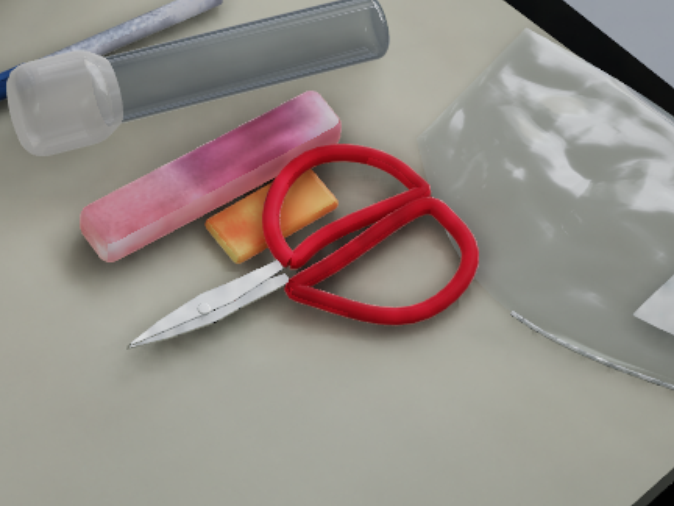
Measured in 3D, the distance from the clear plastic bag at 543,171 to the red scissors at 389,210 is 0.08 m.
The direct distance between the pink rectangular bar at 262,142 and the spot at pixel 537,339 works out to 0.16 m.
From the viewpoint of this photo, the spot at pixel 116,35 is 1.68 m away.
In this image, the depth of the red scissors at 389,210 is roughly 1.64 m.
